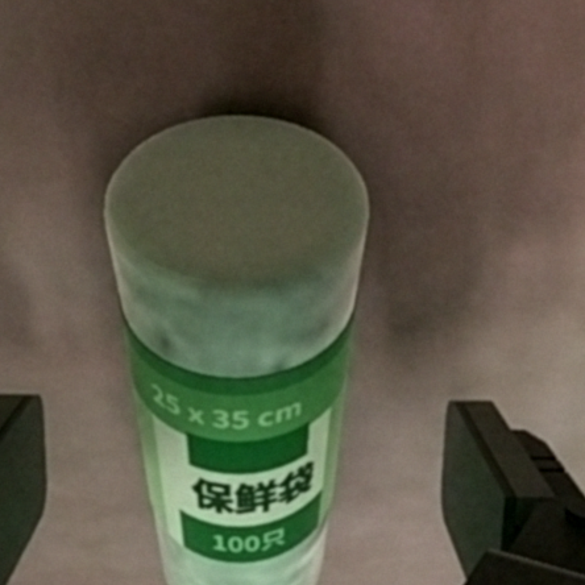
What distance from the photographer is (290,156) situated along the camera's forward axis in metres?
0.122

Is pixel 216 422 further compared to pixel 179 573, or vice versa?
pixel 179 573

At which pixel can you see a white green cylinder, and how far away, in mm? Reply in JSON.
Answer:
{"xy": [253, 337], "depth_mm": 113}

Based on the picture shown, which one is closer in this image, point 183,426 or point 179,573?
point 183,426

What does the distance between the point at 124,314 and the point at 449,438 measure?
5.8 cm

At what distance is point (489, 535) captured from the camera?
0.400ft

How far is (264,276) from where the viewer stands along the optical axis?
0.351 ft

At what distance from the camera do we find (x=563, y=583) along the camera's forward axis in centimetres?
8.5

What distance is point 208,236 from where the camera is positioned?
110 millimetres

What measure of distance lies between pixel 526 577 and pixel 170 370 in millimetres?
55

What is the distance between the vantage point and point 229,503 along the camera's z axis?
143mm

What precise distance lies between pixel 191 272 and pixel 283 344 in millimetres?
17

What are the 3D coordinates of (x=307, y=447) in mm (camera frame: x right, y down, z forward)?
(2, 24, 138)

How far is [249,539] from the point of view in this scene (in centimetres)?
15.1

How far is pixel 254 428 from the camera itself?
0.420 ft

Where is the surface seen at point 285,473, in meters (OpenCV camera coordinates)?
(-0.001, 0.028, 0.139)
